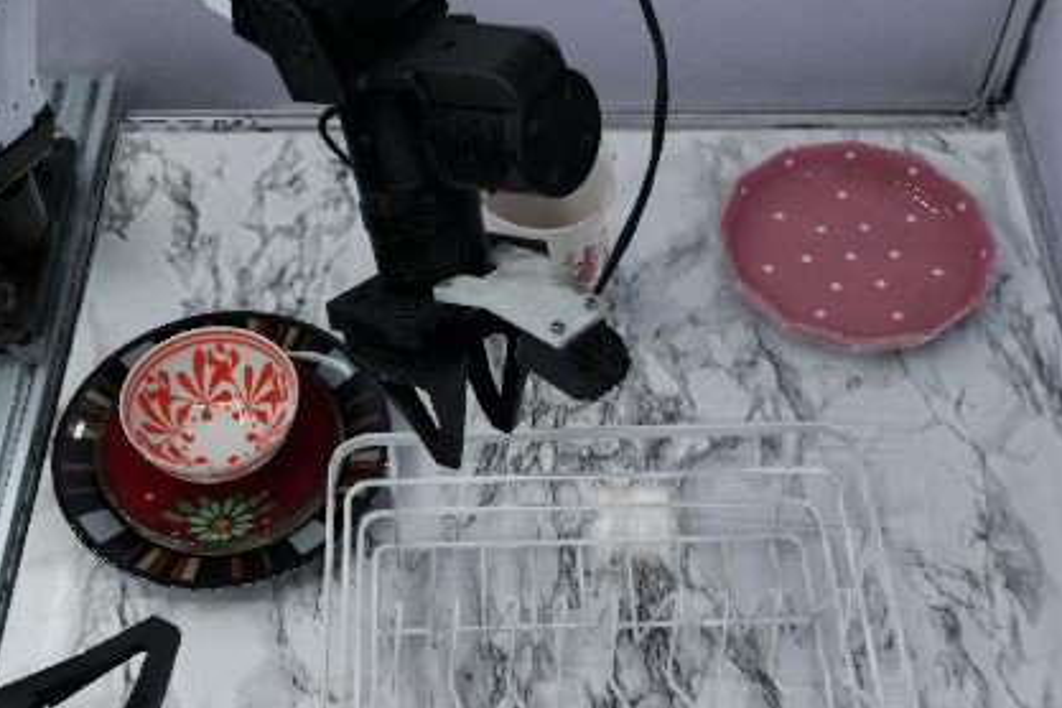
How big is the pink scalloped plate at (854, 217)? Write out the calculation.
True span ≈ 19.4 cm
Edge pixels: (723, 210), (990, 281)
Apparent span = √((990 − 723)² + (281 − 210)²) = 276 px
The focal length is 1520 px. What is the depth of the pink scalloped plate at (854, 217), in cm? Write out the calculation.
Distance = focal length × true span ÷ apparent span = 1520 × 19.4 ÷ 276 = 106.8 cm
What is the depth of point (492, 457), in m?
1.022
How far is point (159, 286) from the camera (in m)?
1.126
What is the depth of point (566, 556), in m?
0.973
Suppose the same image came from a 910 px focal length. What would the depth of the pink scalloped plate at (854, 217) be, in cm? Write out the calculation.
Distance = focal length × true span ÷ apparent span = 910 × 19.4 ÷ 276 = 64.0 cm
